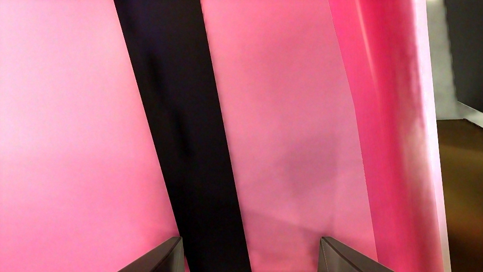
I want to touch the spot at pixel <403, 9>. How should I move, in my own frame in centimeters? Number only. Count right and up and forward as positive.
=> (3.8, 6.4, 1.3)
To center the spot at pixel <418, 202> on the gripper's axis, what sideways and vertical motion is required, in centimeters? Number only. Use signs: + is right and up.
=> (5.0, 1.0)
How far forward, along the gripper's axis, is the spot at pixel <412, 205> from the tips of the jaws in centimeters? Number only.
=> 0.7
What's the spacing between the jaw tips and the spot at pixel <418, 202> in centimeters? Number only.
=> 5.2
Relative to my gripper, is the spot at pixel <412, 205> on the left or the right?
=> right
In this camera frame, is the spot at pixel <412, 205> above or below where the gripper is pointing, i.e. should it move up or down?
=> up
